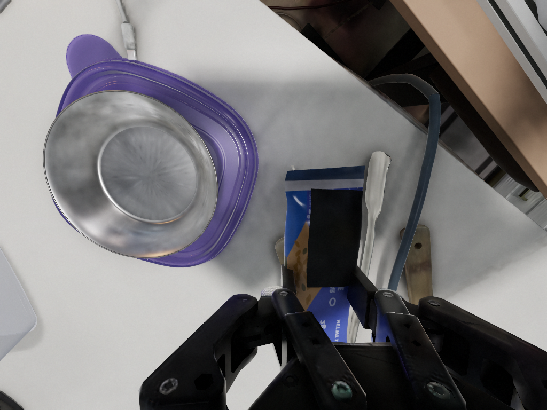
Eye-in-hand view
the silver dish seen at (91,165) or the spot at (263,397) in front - the spot at (263,397)
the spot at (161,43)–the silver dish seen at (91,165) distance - 0.117 m
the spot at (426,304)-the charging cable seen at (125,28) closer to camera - the spot at (426,304)
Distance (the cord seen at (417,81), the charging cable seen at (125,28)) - 0.242 m
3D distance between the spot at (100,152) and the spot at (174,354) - 0.197 m
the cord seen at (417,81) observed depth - 0.219 m
